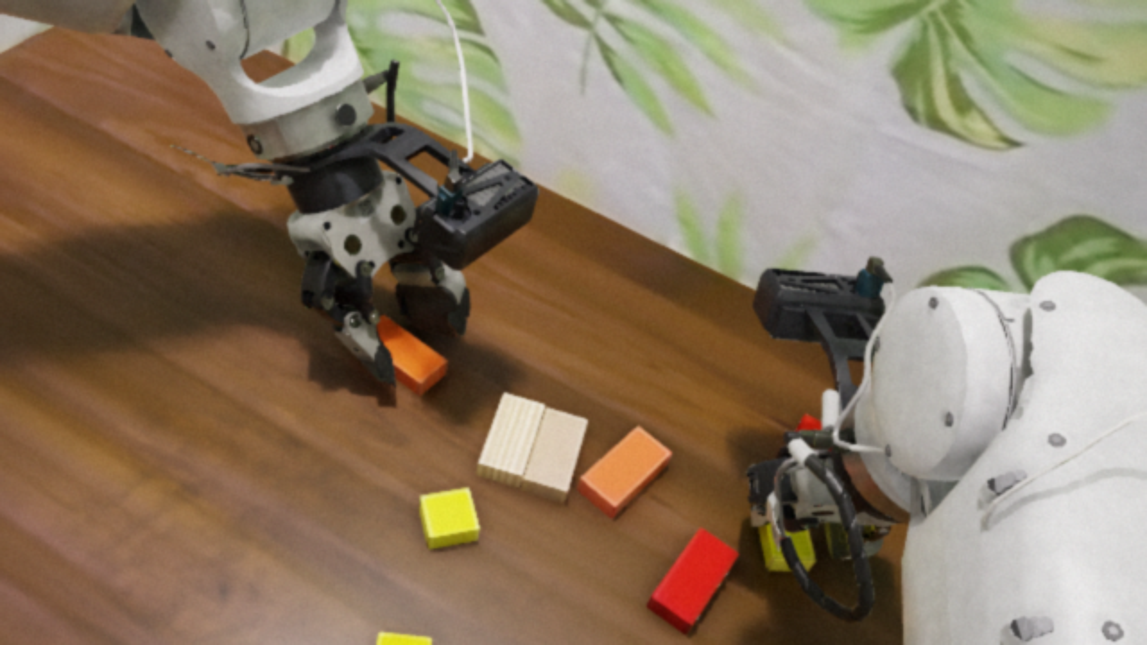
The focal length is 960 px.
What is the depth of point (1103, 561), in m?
0.272
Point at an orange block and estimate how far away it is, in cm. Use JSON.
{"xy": [615, 468], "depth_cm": 61.6}
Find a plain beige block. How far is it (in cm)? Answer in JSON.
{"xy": [554, 464], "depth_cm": 61.0}
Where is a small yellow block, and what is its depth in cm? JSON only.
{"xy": [450, 522], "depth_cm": 57.1}
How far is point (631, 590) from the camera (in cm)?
57.7
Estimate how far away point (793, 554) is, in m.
0.476
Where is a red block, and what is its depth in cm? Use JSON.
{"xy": [683, 604], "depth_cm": 56.1}
